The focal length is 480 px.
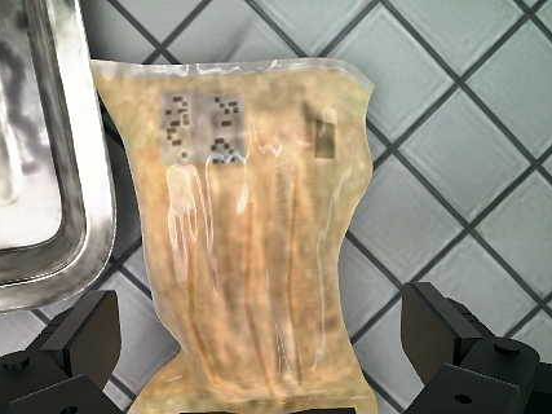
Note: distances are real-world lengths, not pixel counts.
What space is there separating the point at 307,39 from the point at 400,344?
13.4 cm

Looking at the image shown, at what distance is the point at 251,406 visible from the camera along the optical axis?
0.634ft

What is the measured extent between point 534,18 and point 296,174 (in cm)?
12.0

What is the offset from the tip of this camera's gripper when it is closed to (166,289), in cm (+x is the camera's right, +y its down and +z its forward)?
(-3.5, -0.2, 2.1)

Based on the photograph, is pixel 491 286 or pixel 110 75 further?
pixel 491 286

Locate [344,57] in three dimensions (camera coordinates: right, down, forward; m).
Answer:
(0.028, -0.060, 0.194)

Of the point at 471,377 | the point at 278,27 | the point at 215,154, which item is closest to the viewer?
the point at 471,377

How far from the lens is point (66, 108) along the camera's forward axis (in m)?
0.17

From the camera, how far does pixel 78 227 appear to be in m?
0.18

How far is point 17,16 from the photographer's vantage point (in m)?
0.18

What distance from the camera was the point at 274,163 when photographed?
0.544ft

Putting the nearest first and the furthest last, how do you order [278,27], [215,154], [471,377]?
[471,377] → [215,154] → [278,27]

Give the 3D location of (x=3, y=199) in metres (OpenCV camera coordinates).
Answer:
(-0.109, -0.003, 0.188)

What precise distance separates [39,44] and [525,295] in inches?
8.75

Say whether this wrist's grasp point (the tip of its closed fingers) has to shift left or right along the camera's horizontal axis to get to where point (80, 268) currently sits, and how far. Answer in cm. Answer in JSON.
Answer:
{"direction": "left", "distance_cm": 7.0}

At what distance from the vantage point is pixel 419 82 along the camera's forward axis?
196 millimetres

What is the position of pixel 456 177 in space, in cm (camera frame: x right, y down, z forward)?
(7.5, -1.2, 20.2)

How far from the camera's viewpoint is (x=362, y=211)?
201 millimetres

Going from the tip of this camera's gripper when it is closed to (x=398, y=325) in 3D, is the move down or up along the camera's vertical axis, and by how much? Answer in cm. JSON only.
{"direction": "down", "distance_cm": 1.9}

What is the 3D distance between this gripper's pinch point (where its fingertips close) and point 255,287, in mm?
20

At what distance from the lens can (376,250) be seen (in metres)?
0.20

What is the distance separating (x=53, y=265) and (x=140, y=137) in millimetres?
61

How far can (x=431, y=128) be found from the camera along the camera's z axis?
7.83 inches

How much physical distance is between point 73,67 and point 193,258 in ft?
0.27

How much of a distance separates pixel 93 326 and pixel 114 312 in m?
0.02

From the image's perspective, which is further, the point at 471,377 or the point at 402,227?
the point at 402,227

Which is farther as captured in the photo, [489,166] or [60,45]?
[489,166]
